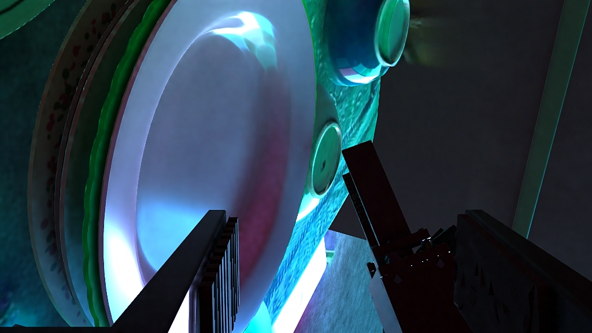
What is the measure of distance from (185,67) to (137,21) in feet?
0.151

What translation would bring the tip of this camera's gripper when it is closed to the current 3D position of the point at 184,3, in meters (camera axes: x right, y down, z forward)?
(-0.057, -0.088, 0.106)

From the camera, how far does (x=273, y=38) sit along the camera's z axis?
343mm

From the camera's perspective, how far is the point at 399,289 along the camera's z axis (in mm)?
330

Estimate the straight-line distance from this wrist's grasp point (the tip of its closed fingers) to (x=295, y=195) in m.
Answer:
0.288

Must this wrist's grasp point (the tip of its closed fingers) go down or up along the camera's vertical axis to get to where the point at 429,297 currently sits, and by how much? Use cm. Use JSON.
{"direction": "down", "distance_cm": 5.4}

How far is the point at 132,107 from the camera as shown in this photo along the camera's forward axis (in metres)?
0.217

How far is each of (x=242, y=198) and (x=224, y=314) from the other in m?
0.283

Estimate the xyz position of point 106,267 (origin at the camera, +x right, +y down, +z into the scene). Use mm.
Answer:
(-73, 39, 221)

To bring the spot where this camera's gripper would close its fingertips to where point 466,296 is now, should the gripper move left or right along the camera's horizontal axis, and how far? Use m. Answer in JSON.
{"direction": "right", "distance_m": 0.025}

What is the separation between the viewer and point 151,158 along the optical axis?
27.6 cm

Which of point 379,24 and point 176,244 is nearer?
point 176,244

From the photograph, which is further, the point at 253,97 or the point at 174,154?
the point at 253,97

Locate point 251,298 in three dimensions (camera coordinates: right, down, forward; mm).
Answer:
(-29, 87, 378)

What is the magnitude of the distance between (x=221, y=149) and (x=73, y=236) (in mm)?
121

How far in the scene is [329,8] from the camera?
0.530 meters

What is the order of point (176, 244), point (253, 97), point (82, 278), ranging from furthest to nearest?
point (253, 97) > point (176, 244) > point (82, 278)

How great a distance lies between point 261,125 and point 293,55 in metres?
0.052

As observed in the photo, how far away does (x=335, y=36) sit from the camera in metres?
0.534

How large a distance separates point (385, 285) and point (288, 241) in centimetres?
10.5

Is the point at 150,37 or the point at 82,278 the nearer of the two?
the point at 150,37

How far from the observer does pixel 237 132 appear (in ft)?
1.180

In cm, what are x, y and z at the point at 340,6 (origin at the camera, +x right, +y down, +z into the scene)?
(4.1, -14.8, 52.6)

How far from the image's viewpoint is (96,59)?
0.229 meters

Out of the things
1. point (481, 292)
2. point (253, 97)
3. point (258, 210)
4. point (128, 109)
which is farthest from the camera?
point (258, 210)

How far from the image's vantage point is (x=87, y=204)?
209mm
